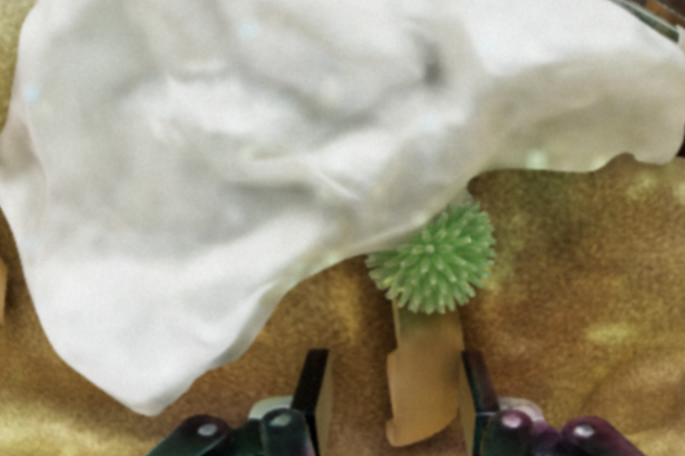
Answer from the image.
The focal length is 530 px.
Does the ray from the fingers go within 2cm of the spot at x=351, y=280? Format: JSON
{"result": false}
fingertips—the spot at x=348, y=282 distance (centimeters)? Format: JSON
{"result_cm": 3.5}
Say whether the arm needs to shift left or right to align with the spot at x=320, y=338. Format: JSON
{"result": "left"}
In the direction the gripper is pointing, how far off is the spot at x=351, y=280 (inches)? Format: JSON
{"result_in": 0.3}
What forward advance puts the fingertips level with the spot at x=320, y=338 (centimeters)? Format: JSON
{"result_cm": 0.8}
